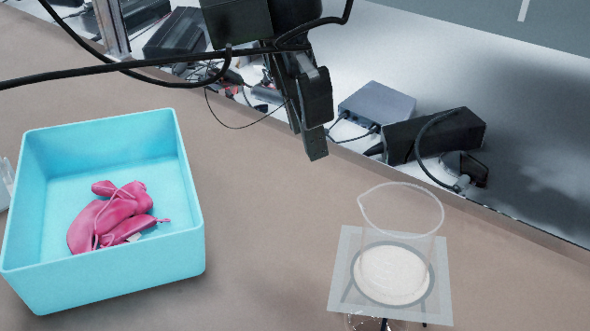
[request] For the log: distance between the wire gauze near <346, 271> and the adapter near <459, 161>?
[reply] I'd say 46.7 centimetres.
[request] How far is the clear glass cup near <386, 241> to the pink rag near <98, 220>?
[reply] 47.8 centimetres
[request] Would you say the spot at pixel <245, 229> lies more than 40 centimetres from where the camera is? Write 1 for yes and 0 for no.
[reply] 1
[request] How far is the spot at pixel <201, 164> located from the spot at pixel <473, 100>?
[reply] Just about 64.0 centimetres.
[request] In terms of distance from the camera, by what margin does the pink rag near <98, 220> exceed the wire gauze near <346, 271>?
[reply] 20.7 centimetres farther.
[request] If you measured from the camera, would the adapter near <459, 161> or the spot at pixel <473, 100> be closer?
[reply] It looks like the adapter near <459, 161> is nearer.
